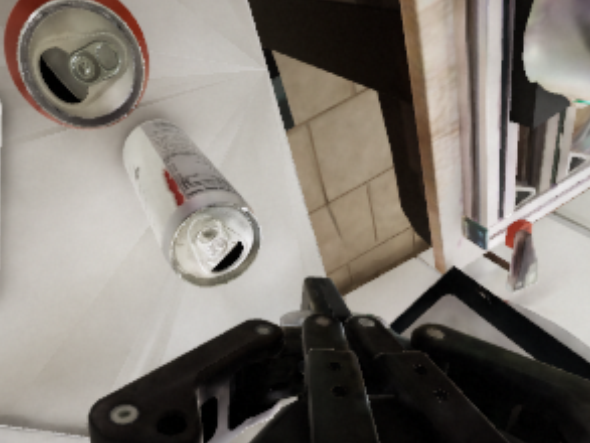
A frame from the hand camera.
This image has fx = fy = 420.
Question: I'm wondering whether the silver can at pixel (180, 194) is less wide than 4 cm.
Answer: nope

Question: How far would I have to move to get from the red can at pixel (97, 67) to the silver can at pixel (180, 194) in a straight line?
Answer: about 7.1 cm

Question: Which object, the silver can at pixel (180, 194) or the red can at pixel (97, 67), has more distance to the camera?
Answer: the silver can

